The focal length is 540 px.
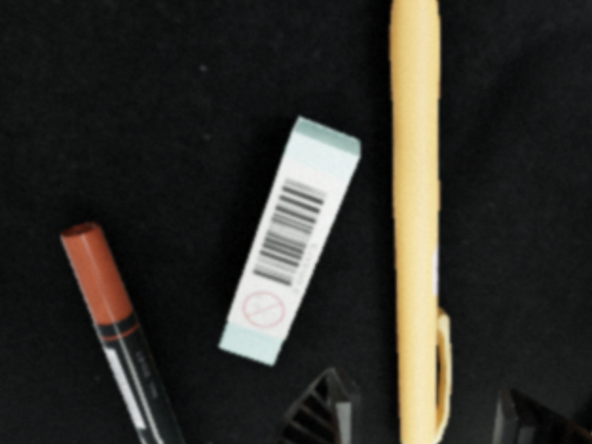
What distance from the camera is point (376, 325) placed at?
147mm

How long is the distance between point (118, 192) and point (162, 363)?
52 mm

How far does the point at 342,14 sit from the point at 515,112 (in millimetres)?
44

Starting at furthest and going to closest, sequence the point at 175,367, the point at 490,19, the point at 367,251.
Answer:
the point at 175,367 → the point at 367,251 → the point at 490,19

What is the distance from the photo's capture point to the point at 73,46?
12.8 centimetres

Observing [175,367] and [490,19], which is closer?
[490,19]

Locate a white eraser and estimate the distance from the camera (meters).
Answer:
(262,334), 0.134 meters

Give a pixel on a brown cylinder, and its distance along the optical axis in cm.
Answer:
[105, 279], 14.0 cm

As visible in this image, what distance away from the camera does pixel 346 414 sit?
0.281ft

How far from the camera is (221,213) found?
139 millimetres

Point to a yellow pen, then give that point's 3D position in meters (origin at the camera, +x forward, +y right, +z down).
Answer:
(418, 88), at (0.112, 0.026, -0.027)

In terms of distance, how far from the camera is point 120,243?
146mm

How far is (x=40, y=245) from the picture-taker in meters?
0.149

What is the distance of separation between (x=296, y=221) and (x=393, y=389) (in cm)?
6.6

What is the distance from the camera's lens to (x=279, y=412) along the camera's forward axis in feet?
0.532

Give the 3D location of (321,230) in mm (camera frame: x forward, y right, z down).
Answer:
(122, 6, 2)

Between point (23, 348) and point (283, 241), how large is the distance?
0.091 m

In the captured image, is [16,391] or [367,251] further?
[16,391]

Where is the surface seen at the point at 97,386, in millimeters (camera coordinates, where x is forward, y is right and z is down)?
(165, -58, 50)

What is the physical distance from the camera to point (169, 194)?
139 millimetres

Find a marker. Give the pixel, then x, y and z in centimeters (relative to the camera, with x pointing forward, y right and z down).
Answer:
(158, 435), at (15.6, -3.9, 6.2)
